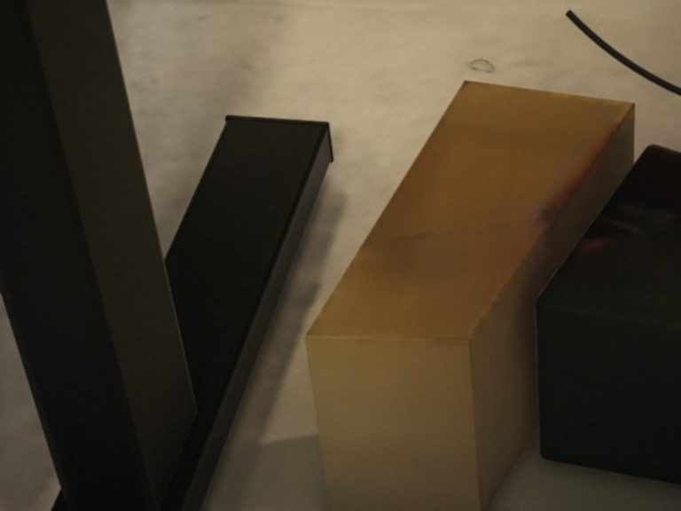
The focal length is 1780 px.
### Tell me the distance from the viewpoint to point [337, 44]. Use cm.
That's 126.3 cm.

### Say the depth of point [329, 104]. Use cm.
I'd say 121.2 cm.

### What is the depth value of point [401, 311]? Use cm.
Roughly 86.0 cm.

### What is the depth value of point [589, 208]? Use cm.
I'd estimate 94.6 cm.

